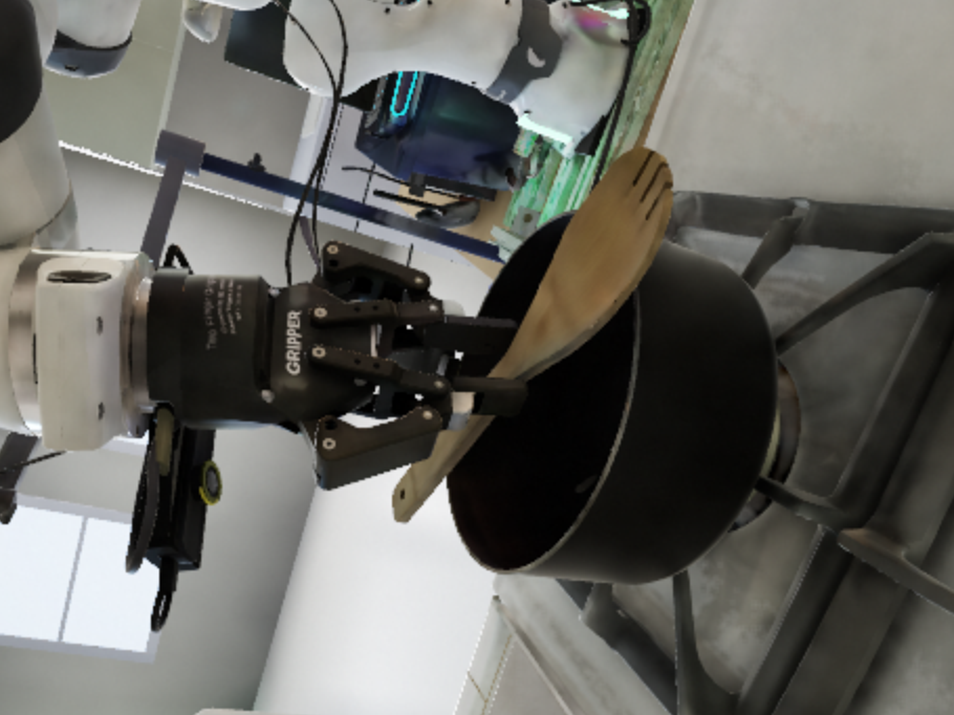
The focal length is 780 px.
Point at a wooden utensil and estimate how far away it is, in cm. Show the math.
Location: (613, 254)
Edges: (540, 372), (658, 153)
Size in pixels = sqrt((658 - 540)**2 + (372 - 153)**2) = 249 px
Real size ~ 10.8 cm
Distance = focal length * real size / size in pixels = 780 * 10.8 / 249 = 33.8 cm
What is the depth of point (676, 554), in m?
0.356
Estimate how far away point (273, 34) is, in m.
1.167
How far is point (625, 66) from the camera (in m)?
0.923
